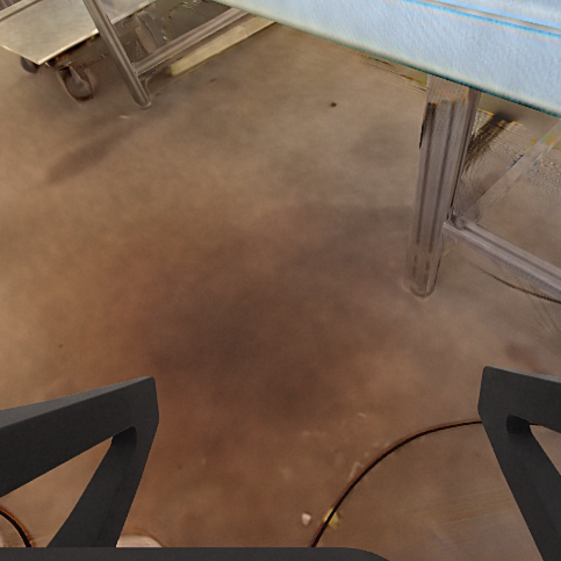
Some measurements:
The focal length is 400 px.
> how far away is the spot at pixel x=438, y=58 from the camera in this shot
1) 397 millimetres
2) 229 millimetres
1
> Which is nearest the camera out of the conveyor located at x=455, y=105 and the spot at pixel x=467, y=241?
1) the conveyor located at x=455, y=105
2) the spot at pixel x=467, y=241
1
> Taking 100 millimetres as the threshold, is the spot at pixel x=4, y=433 beyond it from the camera?
1) Yes
2) No
2
> From the spot at pixel x=4, y=433, how far is the conveyor located at x=455, y=105?
1) 2307 millimetres
2) 453 millimetres
3) 780 millimetres
4) 1341 millimetres
3
